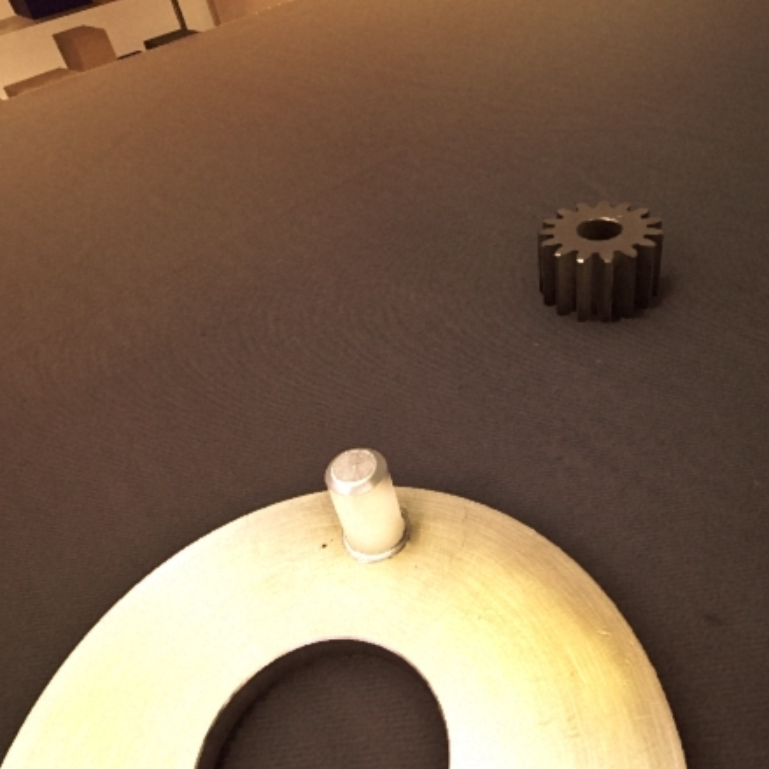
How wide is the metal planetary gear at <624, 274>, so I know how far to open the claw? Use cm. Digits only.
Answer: 4
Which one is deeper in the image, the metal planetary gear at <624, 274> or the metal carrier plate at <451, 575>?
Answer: metal planetary gear
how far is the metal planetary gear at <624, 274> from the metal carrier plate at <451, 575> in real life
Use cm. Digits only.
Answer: 12
